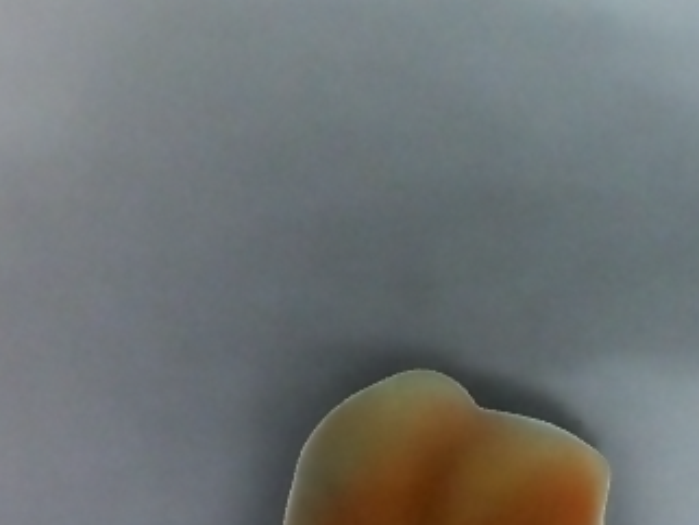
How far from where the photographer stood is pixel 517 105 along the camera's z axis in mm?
219

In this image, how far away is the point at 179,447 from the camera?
0.822 ft

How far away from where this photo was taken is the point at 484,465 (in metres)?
0.208

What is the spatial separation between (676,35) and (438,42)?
51mm

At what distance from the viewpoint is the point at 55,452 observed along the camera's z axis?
25.5cm

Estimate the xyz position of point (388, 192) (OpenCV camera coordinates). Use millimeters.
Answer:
(9, -16, 228)

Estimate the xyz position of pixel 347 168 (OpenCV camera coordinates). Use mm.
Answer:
(0, -21, 228)

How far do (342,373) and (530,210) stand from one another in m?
0.059

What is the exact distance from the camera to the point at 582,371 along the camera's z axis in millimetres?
232

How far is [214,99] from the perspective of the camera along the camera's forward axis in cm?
22.8

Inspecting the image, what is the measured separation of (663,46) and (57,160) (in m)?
0.138

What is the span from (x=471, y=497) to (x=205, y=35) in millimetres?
115

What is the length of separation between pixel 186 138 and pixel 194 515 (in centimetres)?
9.4

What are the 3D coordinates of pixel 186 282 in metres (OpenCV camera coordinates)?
(-0.038, 0.005, 0.240)

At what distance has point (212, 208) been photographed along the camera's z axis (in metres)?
0.234

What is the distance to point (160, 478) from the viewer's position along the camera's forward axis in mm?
253

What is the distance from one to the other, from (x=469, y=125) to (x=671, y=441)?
9.0 centimetres

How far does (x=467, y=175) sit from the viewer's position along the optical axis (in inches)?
8.84
